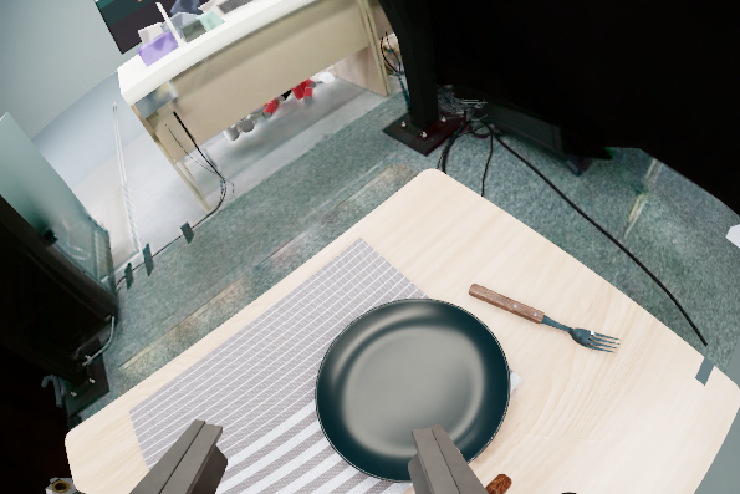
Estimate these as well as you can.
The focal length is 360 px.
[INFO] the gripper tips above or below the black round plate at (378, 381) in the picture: below
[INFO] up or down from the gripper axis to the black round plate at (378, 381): down
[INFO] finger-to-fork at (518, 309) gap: 33 centimetres
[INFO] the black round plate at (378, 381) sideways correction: right 6 centimetres
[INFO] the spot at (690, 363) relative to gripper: right 42 centimetres, down 9 centimetres, forward 12 centimetres
